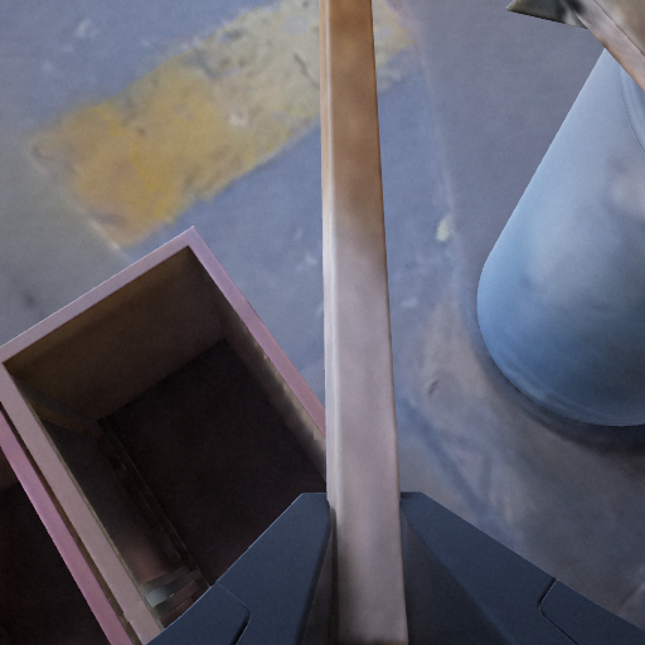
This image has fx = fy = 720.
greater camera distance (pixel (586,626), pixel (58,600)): Pixel (58,600)
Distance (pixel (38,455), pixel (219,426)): 20.3 cm
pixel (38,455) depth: 32.2 cm
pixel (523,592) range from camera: 7.2 cm
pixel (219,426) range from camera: 51.7 cm
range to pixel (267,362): 37.3 cm
